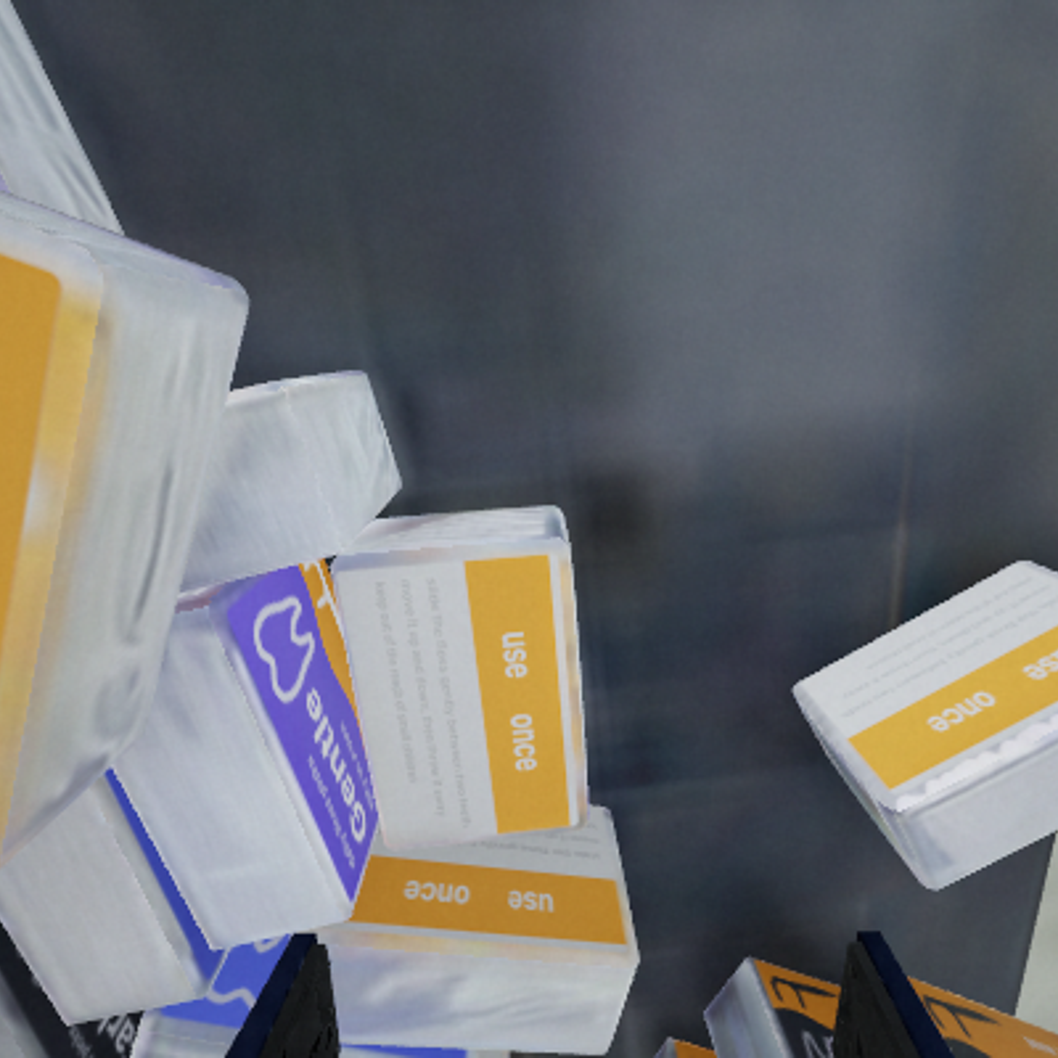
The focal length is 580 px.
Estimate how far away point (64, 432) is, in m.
0.066
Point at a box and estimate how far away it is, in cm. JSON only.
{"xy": [937, 704], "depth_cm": 15.8}
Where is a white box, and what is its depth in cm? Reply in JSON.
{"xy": [432, 641], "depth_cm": 14.0}
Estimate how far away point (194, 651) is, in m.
0.112
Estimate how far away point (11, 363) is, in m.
0.063
